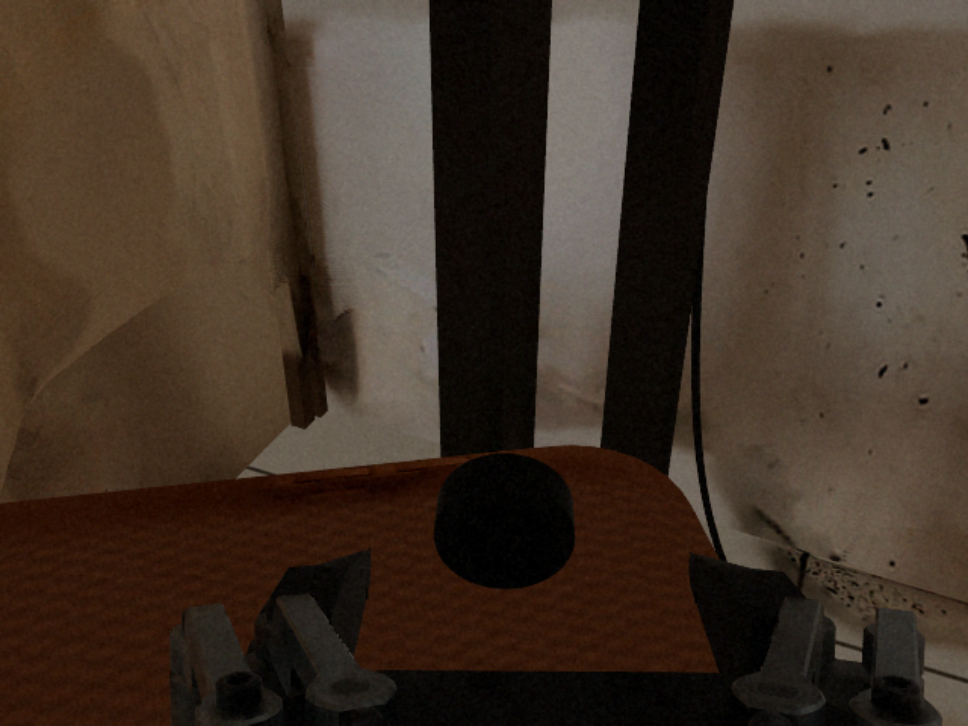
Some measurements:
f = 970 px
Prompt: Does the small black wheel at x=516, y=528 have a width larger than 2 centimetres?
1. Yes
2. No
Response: 1

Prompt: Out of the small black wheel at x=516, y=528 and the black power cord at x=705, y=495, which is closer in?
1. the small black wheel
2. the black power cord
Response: 1

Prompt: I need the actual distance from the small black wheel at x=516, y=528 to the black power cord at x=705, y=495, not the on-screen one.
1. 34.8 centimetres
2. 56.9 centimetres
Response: 2

